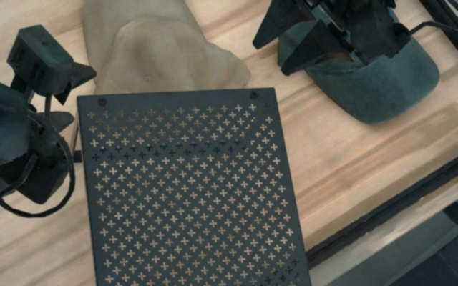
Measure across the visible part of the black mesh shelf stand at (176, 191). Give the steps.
Actual size ≈ 21.8 cm
Endpoints: (86, 195), (293, 186)
Apparent size = √((293 − 86)² + (195 − 186)²) = 207 px
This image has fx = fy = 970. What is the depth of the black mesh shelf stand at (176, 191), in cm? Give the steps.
Depth = focal length × actual size ÷ apparent size = 970 × 21.8 ÷ 207 = 102.2 cm
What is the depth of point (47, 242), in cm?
108.4
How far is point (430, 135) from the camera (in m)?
1.253
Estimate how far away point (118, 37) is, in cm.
115.3
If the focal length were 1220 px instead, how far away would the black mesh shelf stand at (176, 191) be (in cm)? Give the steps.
Depth = focal length × actual size ÷ apparent size = 1220 × 21.8 ÷ 207 = 128.5 cm
